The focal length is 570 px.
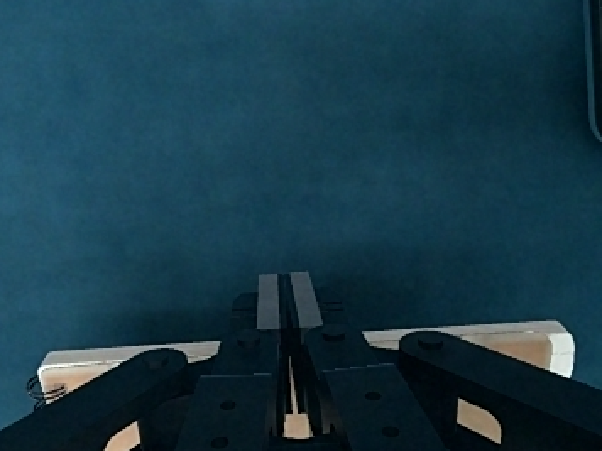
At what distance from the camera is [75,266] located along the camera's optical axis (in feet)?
0.636

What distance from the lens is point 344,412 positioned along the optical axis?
0.082 metres

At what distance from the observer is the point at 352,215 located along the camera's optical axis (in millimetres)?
195

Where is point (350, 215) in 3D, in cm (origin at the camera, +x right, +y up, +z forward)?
(1.6, 0.3, 19.5)

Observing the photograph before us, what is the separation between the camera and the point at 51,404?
0.311 ft

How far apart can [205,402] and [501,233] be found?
5.68 inches

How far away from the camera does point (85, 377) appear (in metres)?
0.158

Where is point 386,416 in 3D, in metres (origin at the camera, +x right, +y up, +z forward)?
(0.012, -0.028, 0.080)

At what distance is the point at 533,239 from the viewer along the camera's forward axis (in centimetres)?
20.3

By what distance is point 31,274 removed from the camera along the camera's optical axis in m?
0.194

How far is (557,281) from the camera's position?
20.9 cm

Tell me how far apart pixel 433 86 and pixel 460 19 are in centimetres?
1.9

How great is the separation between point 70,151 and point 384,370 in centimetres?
13.2

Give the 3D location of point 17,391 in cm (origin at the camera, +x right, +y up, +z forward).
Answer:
(-10.9, -6.4, 21.0)

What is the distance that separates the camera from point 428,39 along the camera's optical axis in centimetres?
17.8
